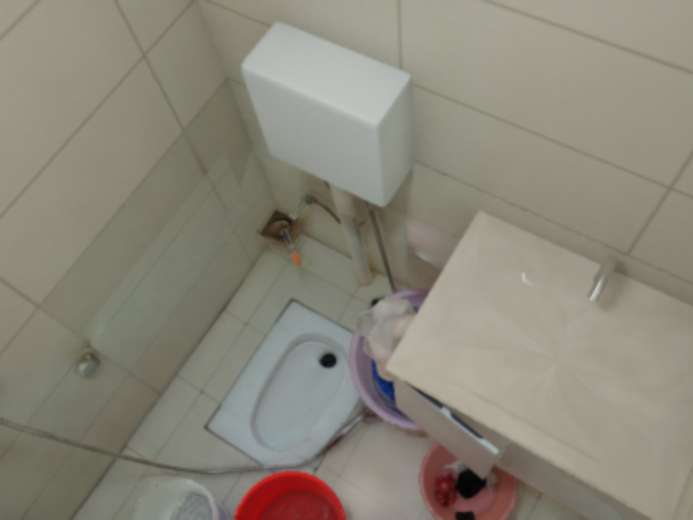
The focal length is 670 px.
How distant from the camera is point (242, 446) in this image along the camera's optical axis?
238.2 cm

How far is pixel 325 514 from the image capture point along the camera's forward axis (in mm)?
2135

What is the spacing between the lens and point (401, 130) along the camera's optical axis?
156.3 centimetres

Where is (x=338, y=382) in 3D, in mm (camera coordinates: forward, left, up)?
(2577, 32, -474)

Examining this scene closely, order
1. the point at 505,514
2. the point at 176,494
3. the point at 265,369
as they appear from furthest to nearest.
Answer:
1. the point at 265,369
2. the point at 176,494
3. the point at 505,514

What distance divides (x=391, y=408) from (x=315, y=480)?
0.47 meters

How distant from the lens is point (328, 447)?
2.33 meters

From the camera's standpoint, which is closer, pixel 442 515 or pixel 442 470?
pixel 442 515

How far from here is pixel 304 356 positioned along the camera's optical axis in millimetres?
2641

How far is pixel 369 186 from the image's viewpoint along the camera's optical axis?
166.8 centimetres

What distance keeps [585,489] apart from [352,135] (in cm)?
102.1

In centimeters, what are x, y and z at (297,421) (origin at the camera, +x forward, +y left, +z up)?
(252.9, 18.5, -61.3)

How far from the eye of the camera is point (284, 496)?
2.17 metres

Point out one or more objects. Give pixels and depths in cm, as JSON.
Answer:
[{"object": "cabinet door", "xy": [455, 434], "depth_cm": 175.0}, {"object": "white squat toilet", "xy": [275, 413], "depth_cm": 255.1}, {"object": "red mottled cloth", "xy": [450, 498], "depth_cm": 218.5}]

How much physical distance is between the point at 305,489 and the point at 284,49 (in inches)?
54.33

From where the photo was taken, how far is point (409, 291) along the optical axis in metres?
2.35

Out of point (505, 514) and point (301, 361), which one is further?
point (301, 361)

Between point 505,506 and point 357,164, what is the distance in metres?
1.23
